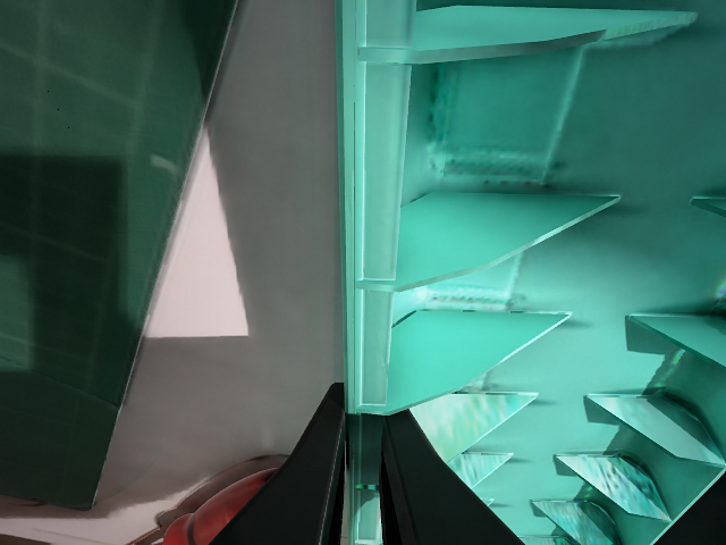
If I'm looking through this camera, how far away is point <182, 108> in cm?
roughly 10.0 cm
If I'm looking through this camera, how far away is point <463, 19> in cm?
roughly 6.1 cm
If I'm looking through this camera, how far away is point <55, 257> in cm?
roughly 12.9 cm
If I'm looking through this camera, how far away is point <315, 481> in cm?
roughly 6.7 cm
